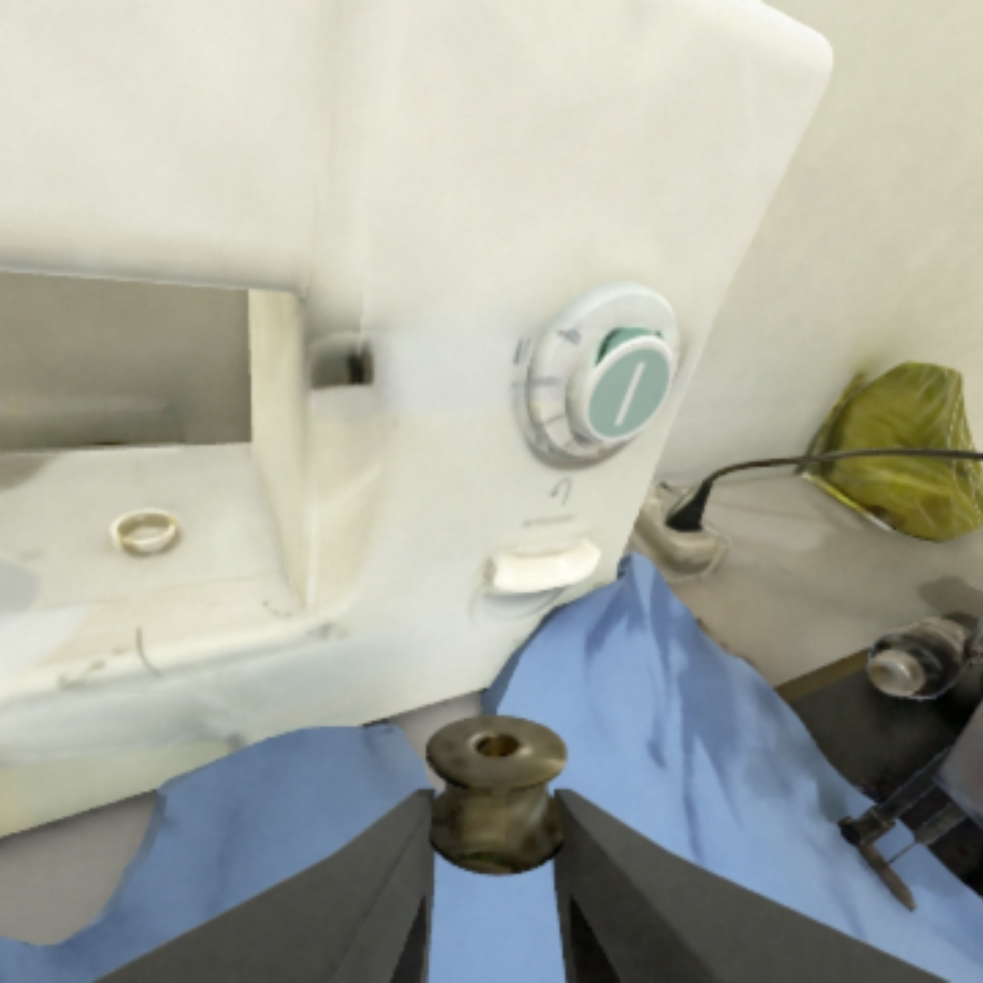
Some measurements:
Which ways, and how much each, should the gripper shift so its fingertips land on the cream ring? Use cm.
Answer:
Left by 15.0 centimetres, up by 3.3 centimetres, forward by 14.3 centimetres
